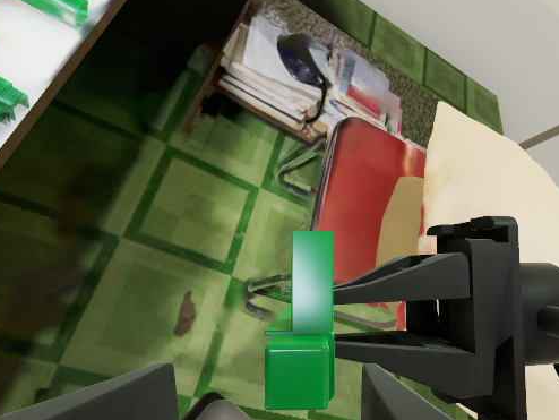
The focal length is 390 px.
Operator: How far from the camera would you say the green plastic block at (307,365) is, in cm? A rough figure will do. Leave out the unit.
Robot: 9
